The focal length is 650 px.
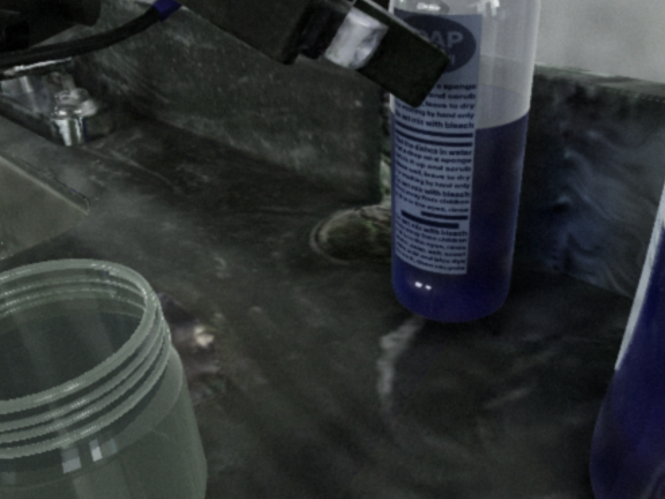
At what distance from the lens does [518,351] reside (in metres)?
0.290

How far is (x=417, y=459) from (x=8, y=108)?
1.725ft

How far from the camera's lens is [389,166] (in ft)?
1.313

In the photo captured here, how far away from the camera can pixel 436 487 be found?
9.03 inches

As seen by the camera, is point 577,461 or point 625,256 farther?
point 625,256

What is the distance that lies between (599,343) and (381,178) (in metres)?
0.172

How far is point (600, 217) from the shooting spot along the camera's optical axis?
0.313 m

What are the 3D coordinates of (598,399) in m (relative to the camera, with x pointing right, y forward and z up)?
(0.108, 0.262, -0.061)

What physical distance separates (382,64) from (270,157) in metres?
0.267

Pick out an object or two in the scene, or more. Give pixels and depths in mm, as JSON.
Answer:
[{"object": "clear jar", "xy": [47, 417], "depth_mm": 158}]

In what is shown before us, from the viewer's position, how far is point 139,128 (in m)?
0.564

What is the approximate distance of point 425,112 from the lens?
0.843 ft

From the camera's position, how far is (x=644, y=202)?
295 mm

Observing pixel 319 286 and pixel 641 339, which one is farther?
pixel 319 286

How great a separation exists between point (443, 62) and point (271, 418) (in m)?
0.152

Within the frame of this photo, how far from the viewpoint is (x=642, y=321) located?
6.74 inches

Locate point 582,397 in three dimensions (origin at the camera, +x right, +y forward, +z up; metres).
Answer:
(0.102, 0.264, -0.061)

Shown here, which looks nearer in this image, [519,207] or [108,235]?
[519,207]
